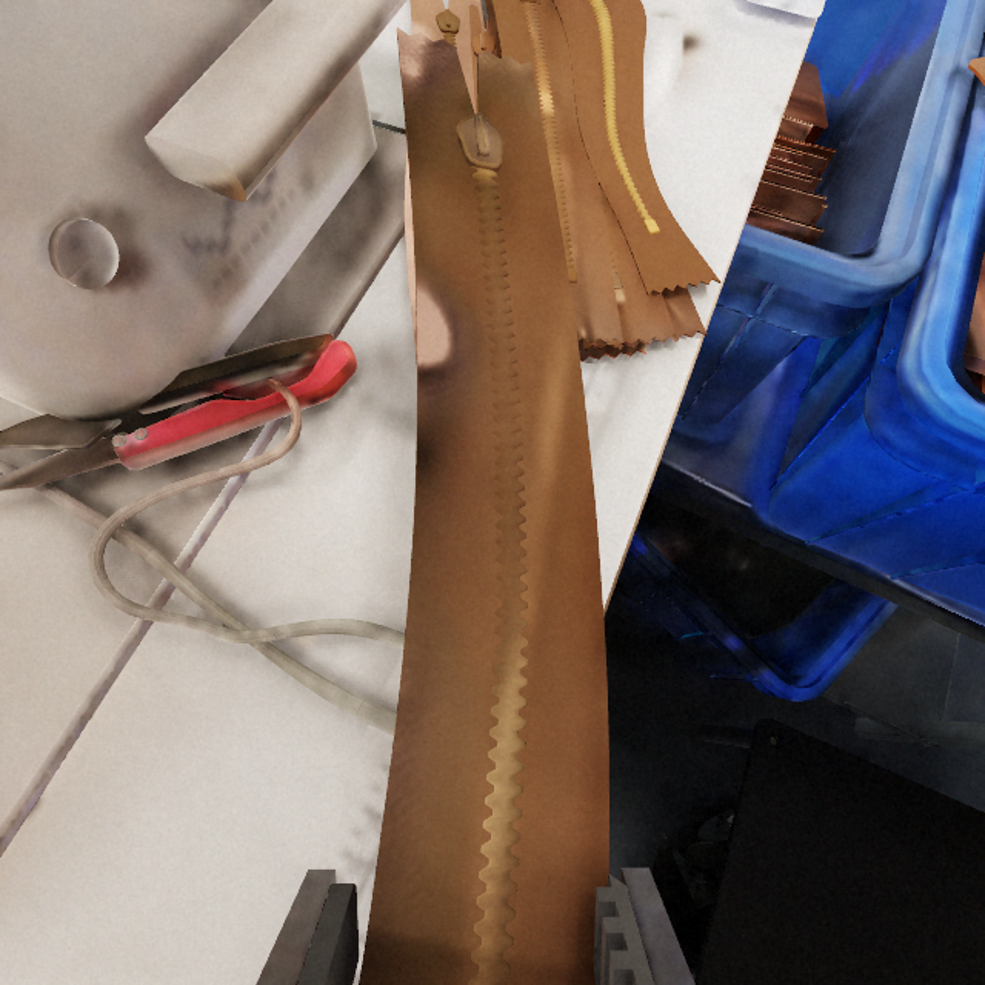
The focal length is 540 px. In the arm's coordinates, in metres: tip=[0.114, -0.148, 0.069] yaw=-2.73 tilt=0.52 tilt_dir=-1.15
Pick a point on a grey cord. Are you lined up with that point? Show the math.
Grey cord: pixel (377, 716)
Where the gripper would land: (485, 821)
Offset right in the image ≈ -0.026 m
Offset up in the image ≈ 0.022 m
Image right, in the arm's axes = (cos(yaw), sin(yaw)) = (cos(-2.73), sin(-2.73)) = (-0.916, -0.400)
Image up, in the arm's axes = (-sin(yaw), cos(yaw)) = (0.400, -0.916)
Move = offset right * image right + offset up * image up = -0.026 * (-0.916, -0.400) + 0.022 * (0.400, -0.916) = (0.033, -0.010) m
Target = tip + move = (0.114, -0.148) + (0.033, -0.010) = (0.147, -0.158) m
Distance to move = sqrt(0.033^2 + (-0.010)^2) = 0.034 m
Lined up (within 0.02 m)? 0.034 >= 0.02, so no
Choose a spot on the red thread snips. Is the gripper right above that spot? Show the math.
Red thread snips: pixel (327, 374)
Where the gripper would land: (485, 821)
Offset right in the image ≈ -0.049 m
Offset up in the image ≈ 0.117 m
Image right, in the arm's axes = (cos(yaw), sin(yaw)) = (cos(-2.73), sin(-2.73)) = (-0.916, -0.400)
Image up, in the arm's axes = (-sin(yaw), cos(yaw)) = (0.400, -0.916)
Move = offset right * image right + offset up * image up = -0.049 * (-0.916, -0.400) + 0.117 * (0.400, -0.916) = (0.092, -0.088) m
Target = tip + move = (0.114, -0.148) + (0.092, -0.088) = (0.206, -0.236) m
Distance to move = sqrt(0.092^2 + (-0.088)^2) = 0.127 m
Lined up (within 0.02 m)? 0.127 >= 0.02, so no
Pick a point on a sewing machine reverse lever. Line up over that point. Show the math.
Sewing machine reverse lever: pixel (297, 40)
Where the gripper would land: (485, 821)
Offset right in the image ≈ -0.042 m
Offset up in the image ≈ 0.164 m
Image right, in the arm's axes = (cos(yaw), sin(yaw)) = (cos(-2.73), sin(-2.73)) = (-0.916, -0.400)
Image up, in the arm's axes = (-sin(yaw), cos(yaw)) = (0.400, -0.916)
Move = offset right * image right + offset up * image up = -0.042 * (-0.916, -0.400) + 0.164 * (0.400, -0.916) = (0.104, -0.133) m
Target = tip + move = (0.114, -0.148) + (0.104, -0.133) = (0.218, -0.281) m
Distance to move = sqrt(0.104^2 + (-0.133)^2) = 0.169 m
Lined up to begin with (within 0.02 m)? 0.169 >= 0.02, so no
